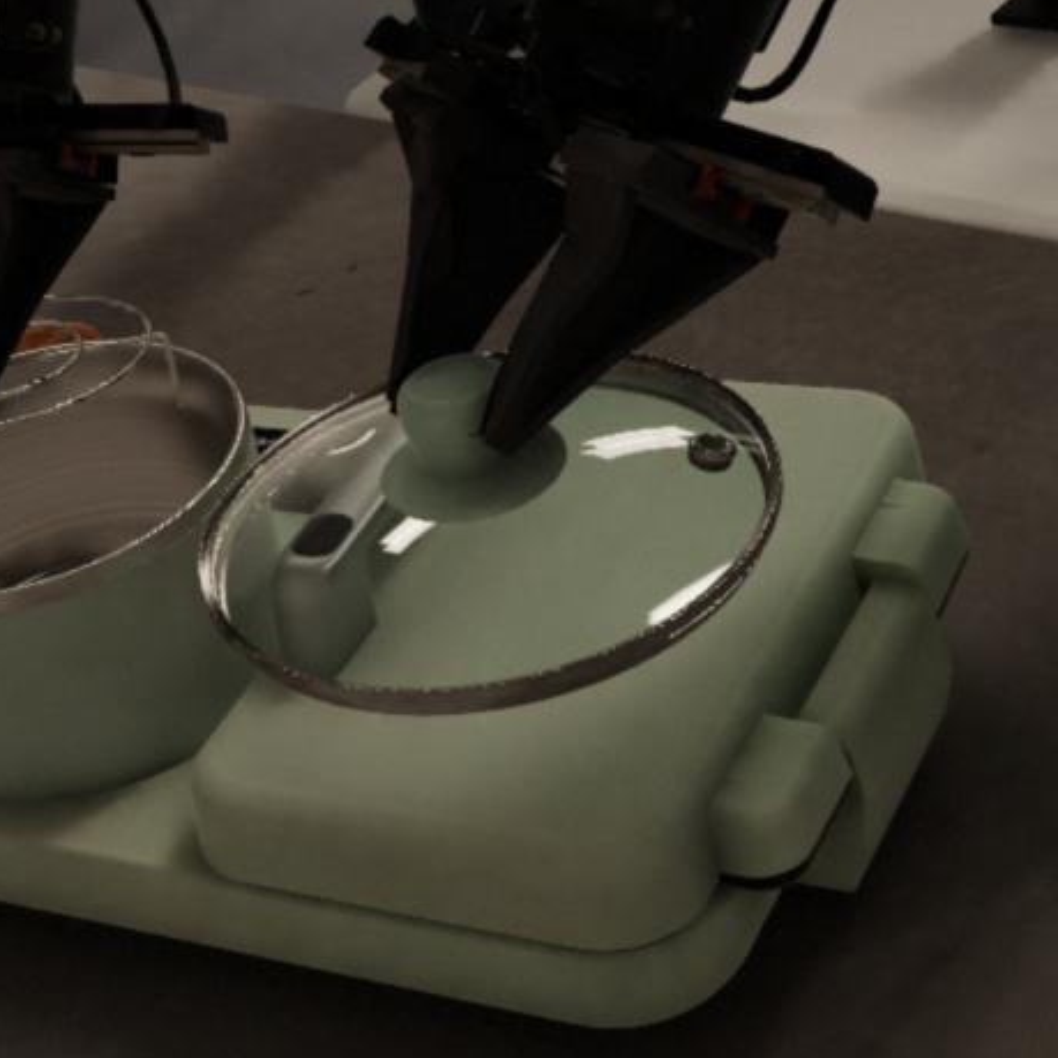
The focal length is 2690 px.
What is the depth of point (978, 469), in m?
1.02
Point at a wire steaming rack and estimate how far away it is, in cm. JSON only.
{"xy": [44, 326], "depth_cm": 92.4}
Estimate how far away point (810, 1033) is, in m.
0.81
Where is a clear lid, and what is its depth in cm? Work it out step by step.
Position in the image: (545, 540)
Edge pixels: (201, 550), (779, 514)
Apparent size = √((779 − 201)² + (550 − 514)²) = 579 px
Actual size ≈ 15.6 cm
Distance = focal length × actual size / apparent size = 2690 × 15.6 / 579 = 72.5 cm
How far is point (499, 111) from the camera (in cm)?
70.9
